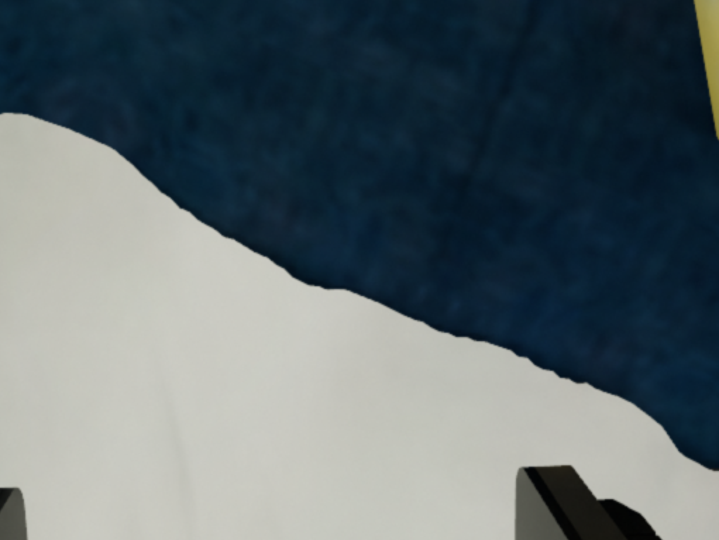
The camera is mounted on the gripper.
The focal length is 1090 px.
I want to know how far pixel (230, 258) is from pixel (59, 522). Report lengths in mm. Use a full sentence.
The vector from pixel (230, 258) to pixel (59, 522) has a length of 85 mm.
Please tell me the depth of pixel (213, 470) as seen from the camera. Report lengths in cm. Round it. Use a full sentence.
Along the camera's viewing axis, pixel (213, 470) is 28 cm out.
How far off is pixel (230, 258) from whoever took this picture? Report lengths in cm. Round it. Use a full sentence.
From the viewpoint of this photo, pixel (230, 258) is 27 cm away.
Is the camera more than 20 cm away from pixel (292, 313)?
yep
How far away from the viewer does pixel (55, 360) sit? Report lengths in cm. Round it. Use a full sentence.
The distance from the camera to pixel (55, 360) is 28 cm.
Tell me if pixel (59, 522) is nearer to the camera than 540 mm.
yep
